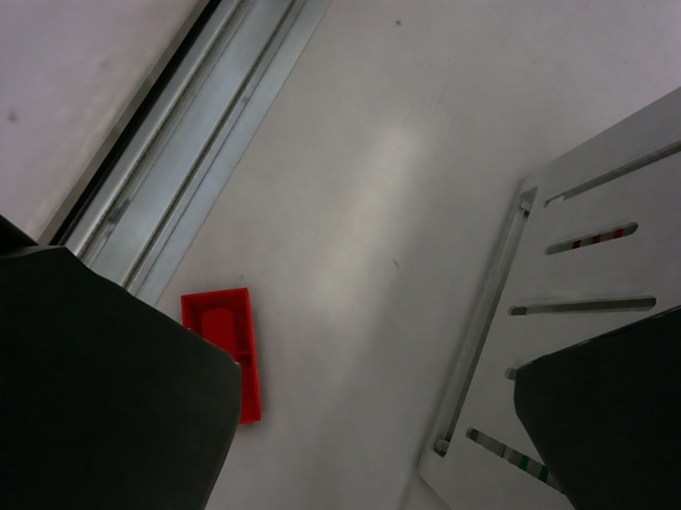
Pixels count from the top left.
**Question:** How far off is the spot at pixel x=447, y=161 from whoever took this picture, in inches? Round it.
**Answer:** From the viewpoint of this photo, the spot at pixel x=447, y=161 is 10 inches away.

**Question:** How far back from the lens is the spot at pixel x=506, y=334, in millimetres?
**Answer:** From where the picture was taken, the spot at pixel x=506, y=334 is about 196 millimetres away.

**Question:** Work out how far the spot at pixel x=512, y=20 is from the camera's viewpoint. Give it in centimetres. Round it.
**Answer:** Seen from the camera, the spot at pixel x=512, y=20 lies at a depth of 28 centimetres.

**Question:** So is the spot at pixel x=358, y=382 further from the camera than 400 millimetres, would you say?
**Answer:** No.

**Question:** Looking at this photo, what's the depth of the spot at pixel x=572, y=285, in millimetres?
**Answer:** The range from the camera to the spot at pixel x=572, y=285 is 166 millimetres.

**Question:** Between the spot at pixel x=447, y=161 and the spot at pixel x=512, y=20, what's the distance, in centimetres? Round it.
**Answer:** The distance separating the spot at pixel x=447, y=161 and the spot at pixel x=512, y=20 is roughly 12 centimetres.

